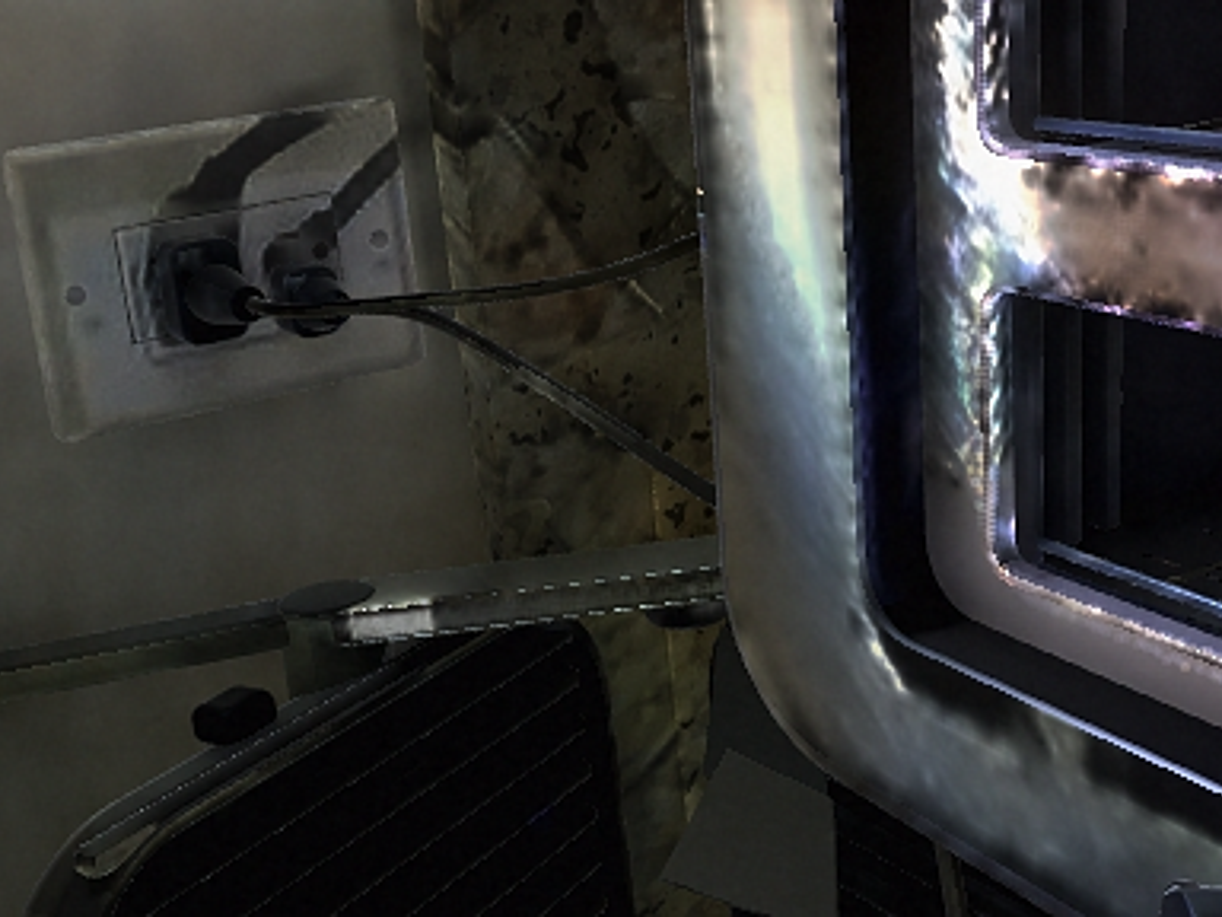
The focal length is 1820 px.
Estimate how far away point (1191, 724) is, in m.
0.229
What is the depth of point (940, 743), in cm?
25.7
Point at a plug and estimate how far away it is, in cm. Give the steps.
Pixel: (195, 310)
Edges: (201, 232), (219, 340)
Span in pixels = sqrt((219 - 201)^2 + (340 - 232)^2) = 109 px
True span: about 3.1 cm
Depth = focal length * true span / span in pixels = 1820 * 3.1 / 109 = 51.8 cm
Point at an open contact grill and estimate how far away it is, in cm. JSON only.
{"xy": [434, 784], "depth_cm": 51.1}
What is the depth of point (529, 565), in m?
0.517
